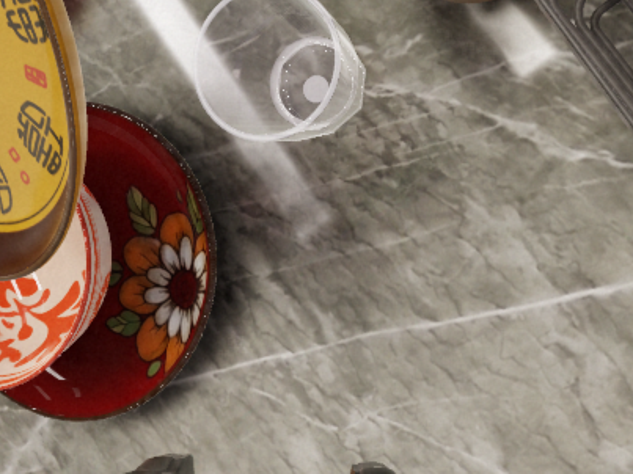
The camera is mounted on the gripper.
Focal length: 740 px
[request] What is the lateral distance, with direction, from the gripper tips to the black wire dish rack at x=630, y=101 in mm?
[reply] It's 104 mm right.
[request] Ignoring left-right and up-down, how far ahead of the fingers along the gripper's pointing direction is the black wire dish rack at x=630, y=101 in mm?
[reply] 154 mm more.
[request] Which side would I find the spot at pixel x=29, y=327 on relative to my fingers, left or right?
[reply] Easy: left.
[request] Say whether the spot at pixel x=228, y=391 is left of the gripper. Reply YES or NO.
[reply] YES
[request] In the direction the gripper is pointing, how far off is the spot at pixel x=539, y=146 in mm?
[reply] Approximately 218 mm.
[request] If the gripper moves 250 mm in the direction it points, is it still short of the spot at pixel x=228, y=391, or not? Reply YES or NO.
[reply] NO
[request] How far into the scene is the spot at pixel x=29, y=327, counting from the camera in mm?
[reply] The spot at pixel x=29, y=327 sits about 369 mm away.
